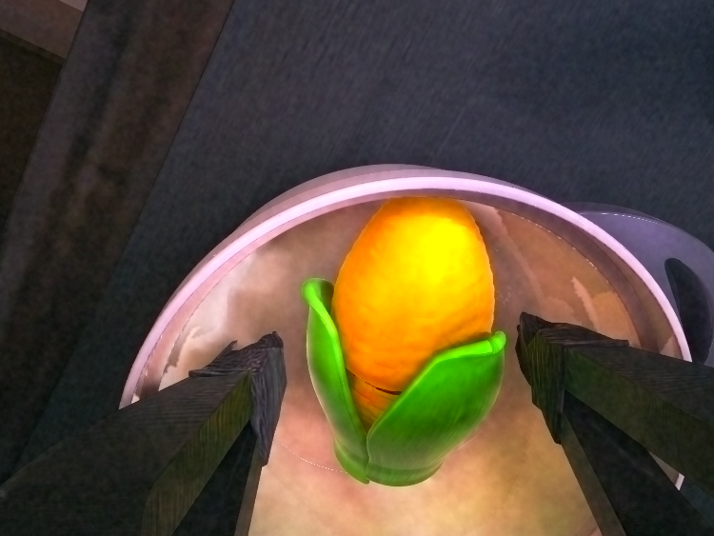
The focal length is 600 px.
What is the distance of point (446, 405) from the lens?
12.4cm

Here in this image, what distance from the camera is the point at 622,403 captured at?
0.324ft

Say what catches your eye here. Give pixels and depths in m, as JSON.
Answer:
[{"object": "toy vegetable", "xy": [370, 450], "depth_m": 0.140}]

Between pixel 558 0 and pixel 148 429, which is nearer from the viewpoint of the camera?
pixel 148 429

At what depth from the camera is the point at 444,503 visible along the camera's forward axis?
0.178 meters

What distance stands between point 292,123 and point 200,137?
0.078 feet

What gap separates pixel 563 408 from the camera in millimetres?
125

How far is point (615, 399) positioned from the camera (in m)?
0.101

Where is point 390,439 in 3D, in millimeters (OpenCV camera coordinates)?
(8, 38, 133)

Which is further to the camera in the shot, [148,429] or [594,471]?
[594,471]

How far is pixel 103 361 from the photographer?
171 millimetres

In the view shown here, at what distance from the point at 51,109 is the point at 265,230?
8.3 cm

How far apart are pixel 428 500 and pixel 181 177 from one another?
4.65 inches

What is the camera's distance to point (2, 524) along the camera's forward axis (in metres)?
0.071

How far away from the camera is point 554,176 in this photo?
0.538 feet

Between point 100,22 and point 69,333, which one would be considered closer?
point 100,22

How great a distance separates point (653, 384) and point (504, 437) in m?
0.093

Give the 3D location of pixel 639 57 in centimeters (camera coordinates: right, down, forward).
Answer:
(7.4, -5.5, 15.6)
